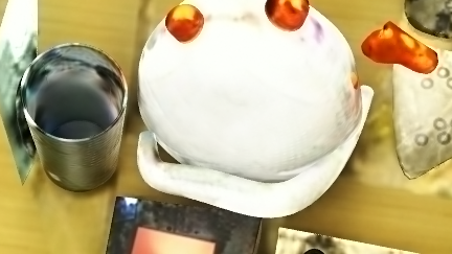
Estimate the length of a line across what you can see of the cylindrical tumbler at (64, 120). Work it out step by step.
True span ≈ 8.1 cm
Opposite edges: (30, 132), (126, 100)
Span in the image = √((126 − 30)² + (132 − 100)²) = 101 px
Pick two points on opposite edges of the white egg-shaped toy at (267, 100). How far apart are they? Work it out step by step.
True span ≈ 18.9 cm
Opposite edges: (139, 65), (362, 127)
Span in the image = √((362 − 139)² + (127 − 65)²) = 231 px
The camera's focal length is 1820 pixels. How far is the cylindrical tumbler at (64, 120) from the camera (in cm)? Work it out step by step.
Depth = focal length × true span ÷ span in the image = 1820 × 8.1 ÷ 101 = 146.0 cm
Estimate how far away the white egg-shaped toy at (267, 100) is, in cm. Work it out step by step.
Depth = focal length × true span ÷ span in the image = 1820 × 18.9 ÷ 231 = 148.9 cm
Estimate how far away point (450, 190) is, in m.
1.501
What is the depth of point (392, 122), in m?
1.532
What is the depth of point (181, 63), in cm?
137.8
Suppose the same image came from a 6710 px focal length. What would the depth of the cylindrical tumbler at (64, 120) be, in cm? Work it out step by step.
Depth = focal length × true span ÷ span in the image = 6710 × 8.1 ÷ 101 = 538.1 cm
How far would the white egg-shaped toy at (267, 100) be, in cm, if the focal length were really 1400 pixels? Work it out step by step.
Depth = focal length × true span ÷ span in the image = 1400 × 18.9 ÷ 231 = 114.5 cm
